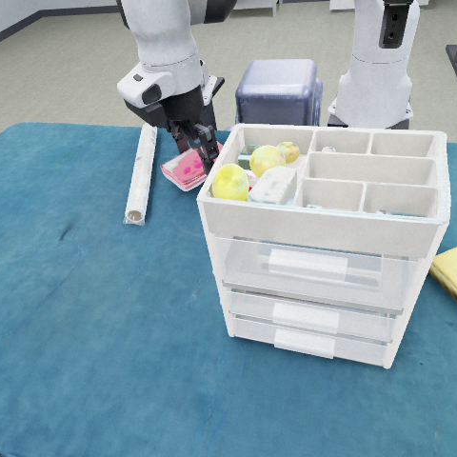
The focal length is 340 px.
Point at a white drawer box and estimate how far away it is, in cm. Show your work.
Pixel: (340, 279)
Endpoints: (206, 241), (436, 250)
Apparent size = sqrt((436 - 206)^2 + (250 - 241)^2) = 230 px
Actual size ≈ 19.9 cm
Depth = focal length * actual size / apparent size = 340 * 19.9 / 230 = 29.4 cm
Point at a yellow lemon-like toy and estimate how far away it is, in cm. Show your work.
Pixel: (230, 178)
Endpoints: (213, 180), (248, 183)
Apparent size = sqrt((248 - 213)^2 + (183 - 180)^2) = 35 px
Actual size ≈ 3.1 cm
Depth = focal length * actual size / apparent size = 340 * 3.1 / 35 = 30.1 cm
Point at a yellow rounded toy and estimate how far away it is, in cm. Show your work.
Pixel: (265, 162)
Endpoints: (250, 167), (281, 152)
Apparent size = sqrt((281 - 250)^2 + (167 - 152)^2) = 34 px
Actual size ≈ 3.4 cm
Depth = focal length * actual size / apparent size = 340 * 3.4 / 34 = 34.0 cm
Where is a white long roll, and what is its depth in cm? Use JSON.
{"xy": [136, 205], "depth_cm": 62.4}
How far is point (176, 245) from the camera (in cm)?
59.5
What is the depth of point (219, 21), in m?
0.55
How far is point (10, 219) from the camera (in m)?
0.69
